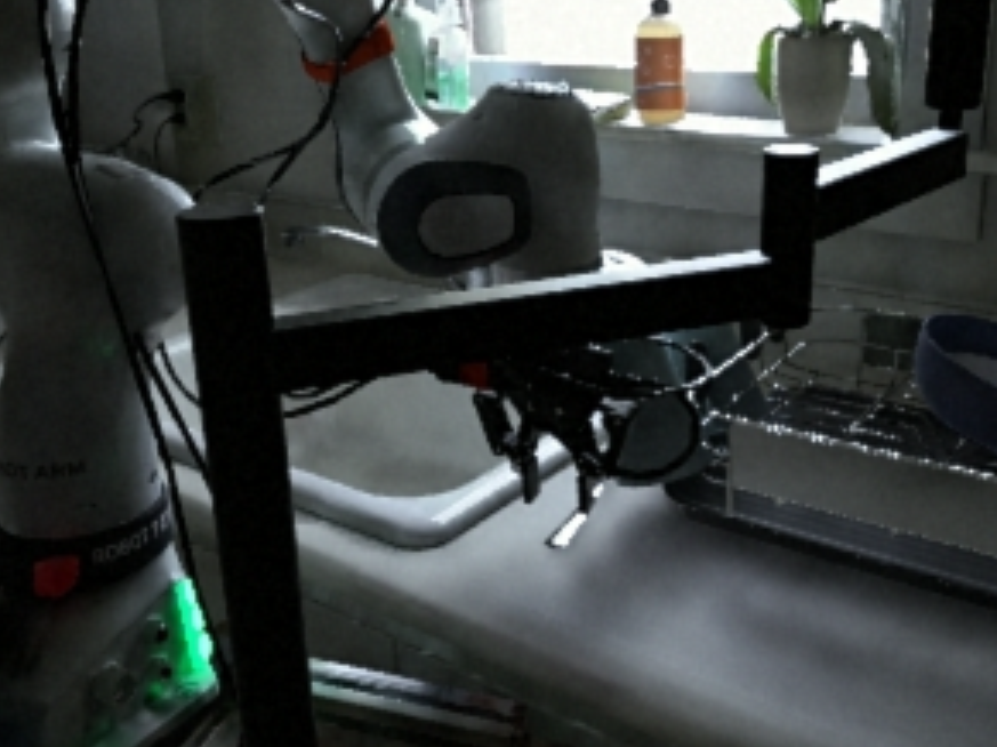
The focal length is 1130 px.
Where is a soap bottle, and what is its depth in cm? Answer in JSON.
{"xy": [669, 42], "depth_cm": 132.3}
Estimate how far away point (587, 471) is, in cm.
90.8
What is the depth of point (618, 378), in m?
0.785
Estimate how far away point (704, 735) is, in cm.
73.1
